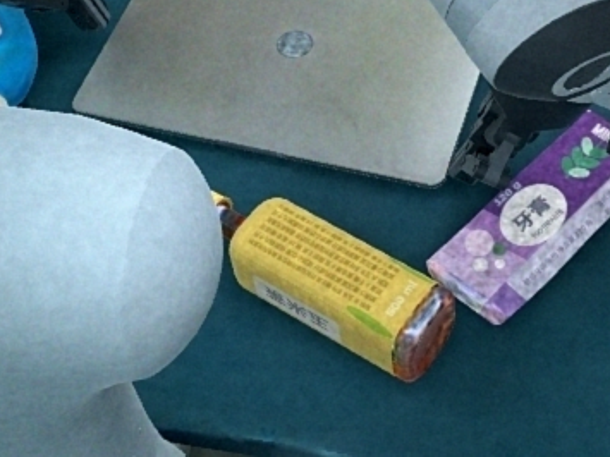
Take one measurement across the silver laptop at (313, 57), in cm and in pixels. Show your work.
Real size ~ 30.3 cm
Opposite edges: (120, 18), (474, 91)
Size in pixels = sqrt((474 - 120)**2 + (91 - 18)**2) = 361 px
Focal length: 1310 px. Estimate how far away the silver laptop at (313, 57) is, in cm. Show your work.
Distance from the camera = focal length * real size / size in pixels = 1310 * 30.3 / 361 = 110.0 cm
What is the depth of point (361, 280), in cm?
86.3
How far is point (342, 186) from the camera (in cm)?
98.7
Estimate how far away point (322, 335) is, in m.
0.91
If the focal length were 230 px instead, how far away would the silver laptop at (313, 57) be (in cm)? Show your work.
Distance from the camera = focal length * real size / size in pixels = 230 * 30.3 / 361 = 19.3 cm
